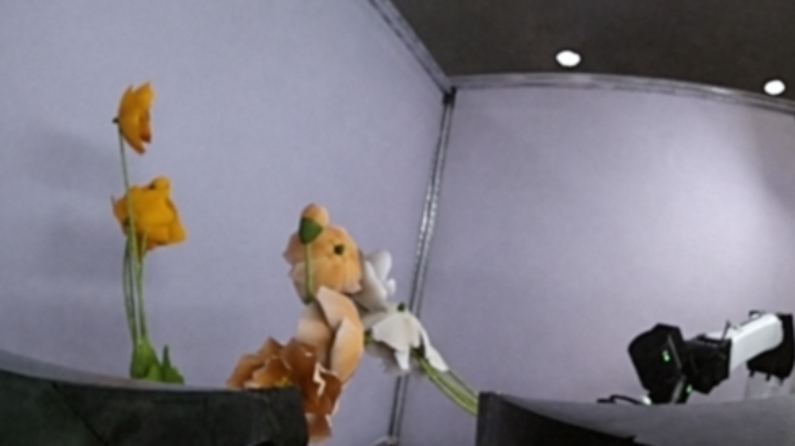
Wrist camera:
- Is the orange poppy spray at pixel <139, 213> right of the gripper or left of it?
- Left.
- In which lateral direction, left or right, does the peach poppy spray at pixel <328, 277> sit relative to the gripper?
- Left.
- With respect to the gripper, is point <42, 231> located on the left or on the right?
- Left.
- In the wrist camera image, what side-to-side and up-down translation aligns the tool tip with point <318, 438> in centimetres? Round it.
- Left by 4 cm, down by 4 cm.
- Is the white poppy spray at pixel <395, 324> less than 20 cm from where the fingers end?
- Yes.
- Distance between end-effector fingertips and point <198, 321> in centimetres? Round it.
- 42 cm.
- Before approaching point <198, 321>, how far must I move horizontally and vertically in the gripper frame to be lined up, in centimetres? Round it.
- Left by 29 cm, down by 7 cm.
